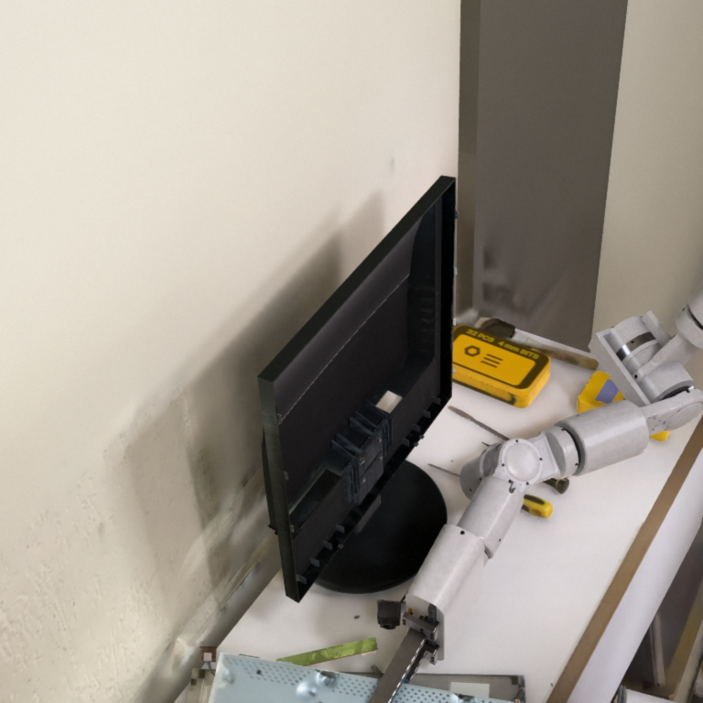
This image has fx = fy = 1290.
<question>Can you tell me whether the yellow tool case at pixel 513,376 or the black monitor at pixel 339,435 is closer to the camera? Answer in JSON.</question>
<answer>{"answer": "black monitor"}</answer>
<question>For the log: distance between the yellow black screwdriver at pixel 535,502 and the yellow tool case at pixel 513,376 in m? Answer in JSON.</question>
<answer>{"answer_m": 0.22}</answer>
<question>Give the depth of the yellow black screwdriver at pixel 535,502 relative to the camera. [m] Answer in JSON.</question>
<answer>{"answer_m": 1.58}</answer>
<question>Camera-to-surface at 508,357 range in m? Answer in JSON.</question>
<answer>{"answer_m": 1.77}</answer>
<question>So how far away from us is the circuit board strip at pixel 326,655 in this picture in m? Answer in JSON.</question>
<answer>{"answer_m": 1.40}</answer>
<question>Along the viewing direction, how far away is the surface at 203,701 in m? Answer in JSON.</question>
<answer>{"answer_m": 1.40}</answer>
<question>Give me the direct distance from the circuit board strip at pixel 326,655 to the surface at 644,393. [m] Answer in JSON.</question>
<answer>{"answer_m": 0.52}</answer>
